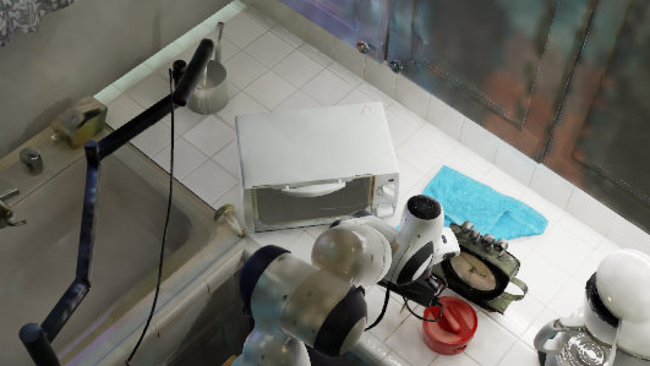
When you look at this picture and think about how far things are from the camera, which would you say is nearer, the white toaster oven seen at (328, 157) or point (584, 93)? point (584, 93)
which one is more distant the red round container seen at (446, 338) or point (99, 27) point (99, 27)
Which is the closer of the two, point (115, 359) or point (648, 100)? point (648, 100)
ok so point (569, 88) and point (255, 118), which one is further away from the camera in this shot point (255, 118)
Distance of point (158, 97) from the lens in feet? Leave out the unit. 7.8
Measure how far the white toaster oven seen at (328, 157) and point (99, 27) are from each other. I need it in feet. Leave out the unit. 2.3
